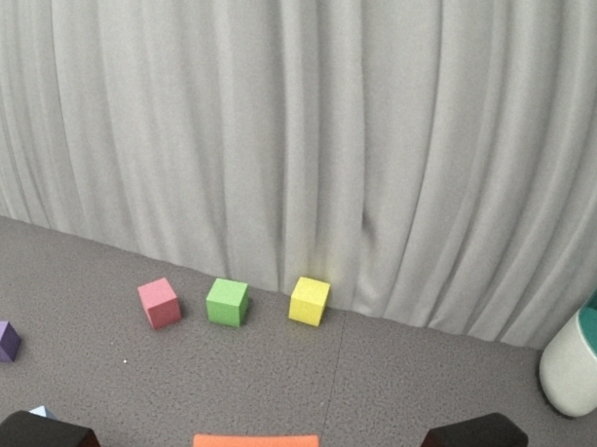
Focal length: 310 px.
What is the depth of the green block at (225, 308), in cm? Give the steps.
Real span ~ 7.4 cm
Opposite edges: (222, 324), (231, 280)
Span in the image = sqrt((231 - 222)**2 + (324 - 280)**2) = 45 px
Depth = focal length * real span / span in the image = 310 * 7.4 / 45 = 51.0 cm
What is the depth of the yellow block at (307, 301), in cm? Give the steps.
Real span ~ 7.3 cm
Opposite edges: (302, 322), (314, 280)
Span in the image = sqrt((314 - 302)**2 + (322 - 280)**2) = 44 px
Depth = focal length * real span / span in the image = 310 * 7.3 / 44 = 51.4 cm
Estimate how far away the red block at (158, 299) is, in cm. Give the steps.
Real span ~ 7.7 cm
Opposite edges: (151, 282), (169, 324)
Span in the image = sqrt((169 - 151)**2 + (324 - 282)**2) = 46 px
Depth = focal length * real span / span in the image = 310 * 7.7 / 46 = 51.9 cm
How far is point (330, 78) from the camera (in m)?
0.324
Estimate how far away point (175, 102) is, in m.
0.412
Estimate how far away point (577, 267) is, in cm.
31.2
